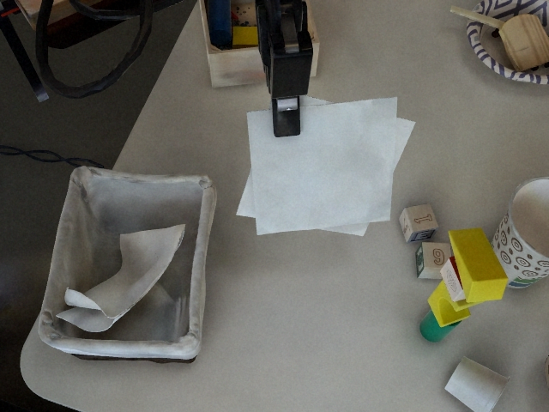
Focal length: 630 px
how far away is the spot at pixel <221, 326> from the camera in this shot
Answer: Roughly 64.4 centimeters.
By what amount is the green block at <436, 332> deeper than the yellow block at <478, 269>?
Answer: About 11.8 centimeters further away.
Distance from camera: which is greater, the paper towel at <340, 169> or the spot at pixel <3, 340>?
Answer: The spot at pixel <3, 340> is deeper.
